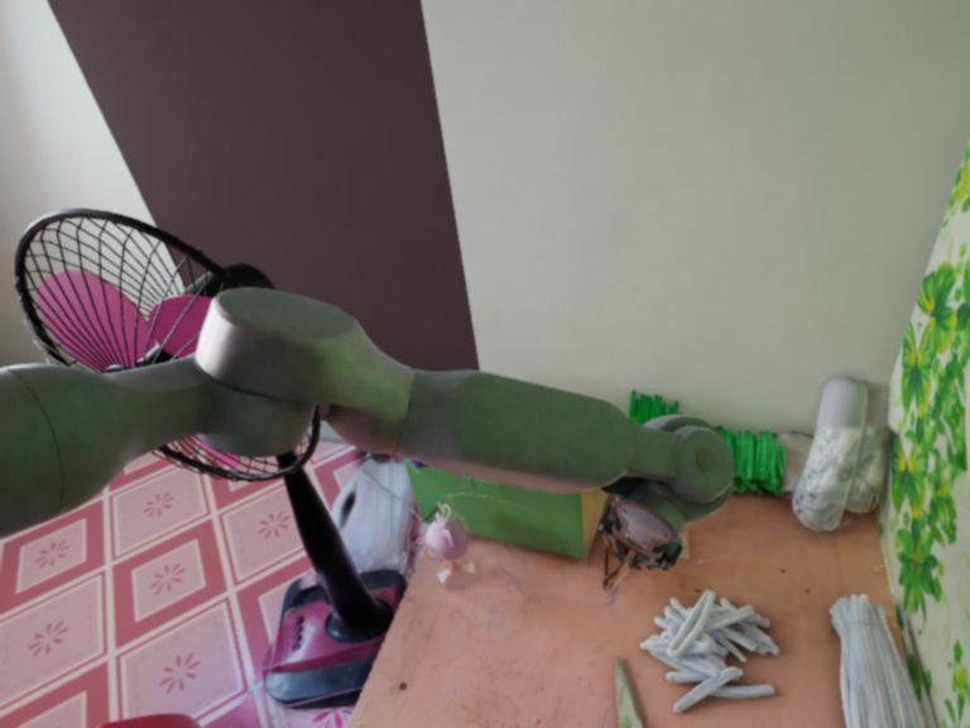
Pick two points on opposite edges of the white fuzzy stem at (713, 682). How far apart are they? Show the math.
True size ≈ 8.6 cm
Endpoints: (673, 710), (737, 667)
Apparent size = √((737 - 673)² + (710 - 667)²) = 77 px
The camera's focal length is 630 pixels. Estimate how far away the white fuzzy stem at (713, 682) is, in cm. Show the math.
Distance = focal length · true size / apparent size = 630 · 8.6 / 77 = 70.4 cm
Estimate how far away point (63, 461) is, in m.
0.32
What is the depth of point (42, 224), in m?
0.63
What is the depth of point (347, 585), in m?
1.10
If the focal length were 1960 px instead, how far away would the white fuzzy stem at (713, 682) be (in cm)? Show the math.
Distance = focal length · true size / apparent size = 1960 · 8.6 / 77 = 218.9 cm
